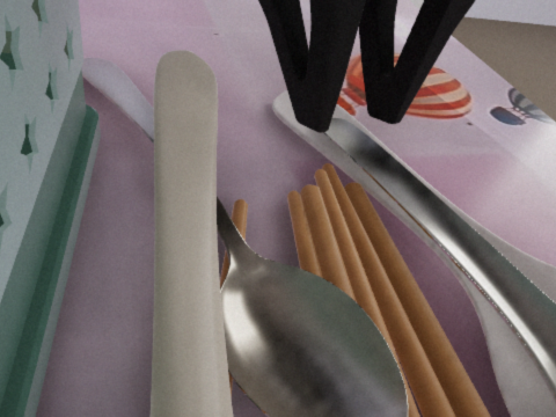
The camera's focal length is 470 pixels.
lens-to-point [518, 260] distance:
12 cm.
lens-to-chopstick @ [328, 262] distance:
12 cm.
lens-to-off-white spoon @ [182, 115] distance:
12 cm.
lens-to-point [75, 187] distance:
12 cm.
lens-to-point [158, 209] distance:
10 cm.
